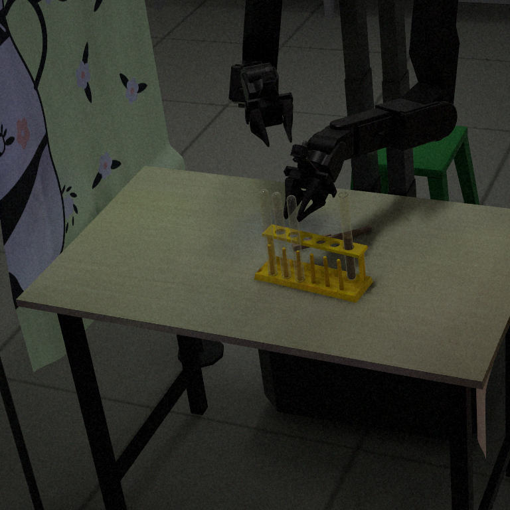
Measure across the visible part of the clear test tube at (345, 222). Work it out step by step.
Physical span ≈ 12.5 cm
Edges: (342, 192), (349, 250)
Span in pixels = √((349 - 342)² + (250 - 192)²) = 58 px
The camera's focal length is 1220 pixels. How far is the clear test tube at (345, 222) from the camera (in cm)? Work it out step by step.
Distance from the camera = focal length × physical span / span in pixels = 1220 × 12.5 / 58 = 262.9 cm
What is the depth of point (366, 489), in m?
3.045
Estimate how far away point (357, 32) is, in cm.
285.6
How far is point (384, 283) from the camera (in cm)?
251.3
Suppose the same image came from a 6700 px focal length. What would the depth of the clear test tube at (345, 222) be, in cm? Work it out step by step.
Distance from the camera = focal length × physical span / span in pixels = 6700 × 12.5 / 58 = 1444.0 cm
